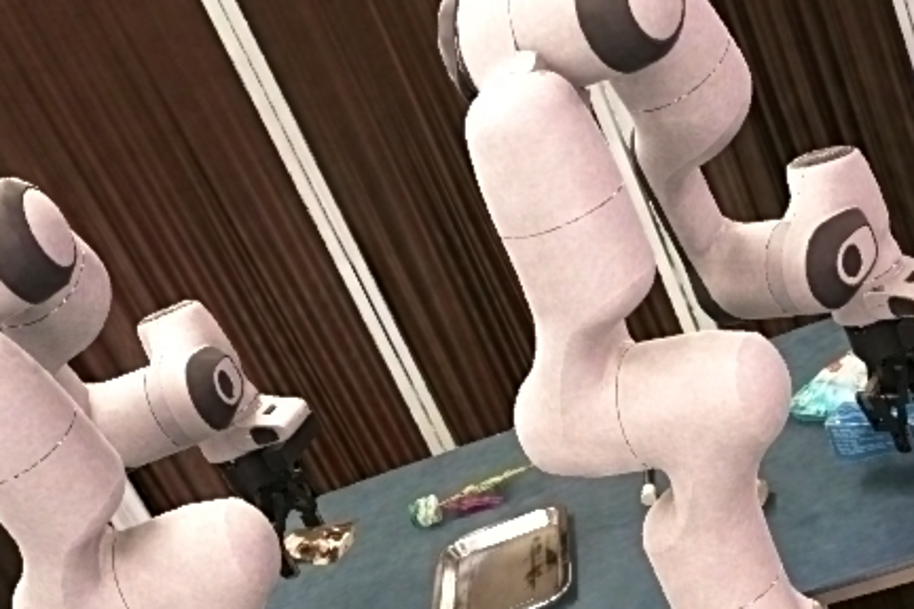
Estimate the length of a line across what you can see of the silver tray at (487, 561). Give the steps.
True span ≈ 17.9 cm
Edges: (434, 598), (568, 547)
Span in pixels = √((568 - 434)² + (598 - 547)²) = 143 px
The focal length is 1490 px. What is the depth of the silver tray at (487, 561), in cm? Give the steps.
Depth = focal length · true span / span in pixels = 1490 · 17.9 / 143 = 186.5 cm
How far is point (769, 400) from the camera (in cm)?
121.1
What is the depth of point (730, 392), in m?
1.199
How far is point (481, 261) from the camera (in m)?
2.253
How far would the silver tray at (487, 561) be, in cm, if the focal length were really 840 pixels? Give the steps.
Depth = focal length · true span / span in pixels = 840 · 17.9 / 143 = 105.1 cm
